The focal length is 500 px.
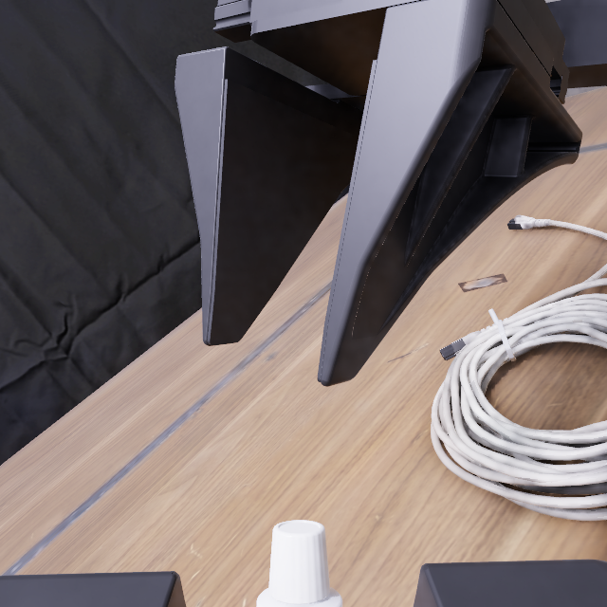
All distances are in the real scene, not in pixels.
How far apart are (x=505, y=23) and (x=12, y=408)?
844 mm

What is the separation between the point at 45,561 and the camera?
435 millimetres

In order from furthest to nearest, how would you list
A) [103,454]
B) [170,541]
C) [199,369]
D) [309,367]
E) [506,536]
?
[199,369]
[103,454]
[309,367]
[170,541]
[506,536]

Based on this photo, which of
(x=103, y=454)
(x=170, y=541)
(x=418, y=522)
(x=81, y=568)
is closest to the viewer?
(x=418, y=522)

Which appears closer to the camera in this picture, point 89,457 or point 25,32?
point 89,457

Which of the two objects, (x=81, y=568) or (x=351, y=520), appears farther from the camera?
(x=81, y=568)

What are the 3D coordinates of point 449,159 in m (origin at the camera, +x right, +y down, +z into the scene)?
(0.034, -0.033, 0.116)

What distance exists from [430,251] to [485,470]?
0.611 ft

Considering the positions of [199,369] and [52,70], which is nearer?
[199,369]

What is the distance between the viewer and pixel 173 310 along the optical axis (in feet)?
2.896

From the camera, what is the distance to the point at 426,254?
13.3 centimetres

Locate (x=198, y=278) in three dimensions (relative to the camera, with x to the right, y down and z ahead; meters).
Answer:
(-0.190, -0.045, 0.909)

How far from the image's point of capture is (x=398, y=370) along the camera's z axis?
41.6 centimetres

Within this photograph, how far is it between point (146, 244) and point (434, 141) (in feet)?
2.733

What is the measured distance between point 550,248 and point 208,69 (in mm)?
411

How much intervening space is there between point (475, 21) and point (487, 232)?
484 mm

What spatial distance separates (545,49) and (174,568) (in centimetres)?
37.0

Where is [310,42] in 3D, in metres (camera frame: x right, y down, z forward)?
(0.002, -0.064, 0.123)

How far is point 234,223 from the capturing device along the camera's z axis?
0.448ft

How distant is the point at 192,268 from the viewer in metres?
0.905

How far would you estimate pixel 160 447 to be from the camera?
503 mm

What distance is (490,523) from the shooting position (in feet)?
0.873

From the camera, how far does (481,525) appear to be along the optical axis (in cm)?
26.7
